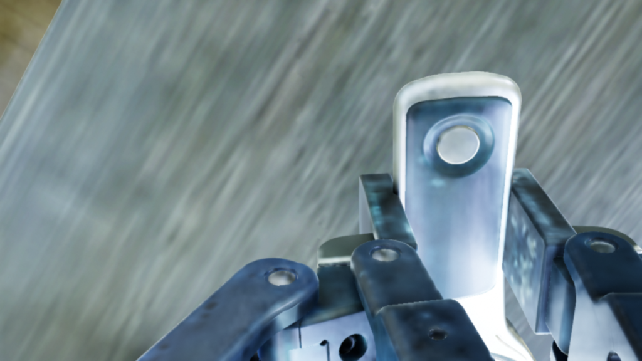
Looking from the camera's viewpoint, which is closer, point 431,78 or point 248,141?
point 431,78

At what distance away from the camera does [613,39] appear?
25.6cm

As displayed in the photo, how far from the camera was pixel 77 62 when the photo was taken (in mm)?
257

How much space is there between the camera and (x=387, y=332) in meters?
0.098

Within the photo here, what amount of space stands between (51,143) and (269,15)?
9.5 centimetres

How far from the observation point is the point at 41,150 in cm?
26.6

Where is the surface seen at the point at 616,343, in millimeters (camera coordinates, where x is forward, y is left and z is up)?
(99, -41, -23)

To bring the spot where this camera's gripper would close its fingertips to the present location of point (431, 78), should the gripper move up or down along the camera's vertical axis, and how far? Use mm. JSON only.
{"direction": "up", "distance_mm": 27}

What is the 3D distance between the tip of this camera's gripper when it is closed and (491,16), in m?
0.110

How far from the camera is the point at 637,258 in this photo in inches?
4.73

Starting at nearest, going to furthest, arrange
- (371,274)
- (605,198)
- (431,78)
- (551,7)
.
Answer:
(371,274) → (431,78) → (551,7) → (605,198)

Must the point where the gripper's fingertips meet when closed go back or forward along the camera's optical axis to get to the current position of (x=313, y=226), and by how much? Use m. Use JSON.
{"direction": "forward", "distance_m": 0.105}

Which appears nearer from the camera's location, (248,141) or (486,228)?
(486,228)

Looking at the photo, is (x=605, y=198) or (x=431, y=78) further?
(x=605, y=198)

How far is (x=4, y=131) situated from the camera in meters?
0.264

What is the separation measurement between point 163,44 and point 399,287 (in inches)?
6.74

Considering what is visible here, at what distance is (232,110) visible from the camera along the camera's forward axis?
262mm

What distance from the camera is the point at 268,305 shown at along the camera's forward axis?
110 millimetres

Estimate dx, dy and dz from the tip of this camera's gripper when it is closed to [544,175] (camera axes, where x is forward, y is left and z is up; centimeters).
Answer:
(10.0, -5.6, 0.9)

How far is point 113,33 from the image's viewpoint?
0.254m

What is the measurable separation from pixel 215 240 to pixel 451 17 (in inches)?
4.80

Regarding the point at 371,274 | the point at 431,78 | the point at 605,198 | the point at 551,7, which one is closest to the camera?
the point at 371,274

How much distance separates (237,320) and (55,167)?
186 mm

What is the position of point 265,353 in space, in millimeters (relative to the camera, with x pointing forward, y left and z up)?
(119, 9, -29)

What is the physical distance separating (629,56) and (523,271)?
14.6cm

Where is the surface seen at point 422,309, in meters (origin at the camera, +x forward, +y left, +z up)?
(0.100, -0.014, -0.018)

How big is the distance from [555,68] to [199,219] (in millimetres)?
145
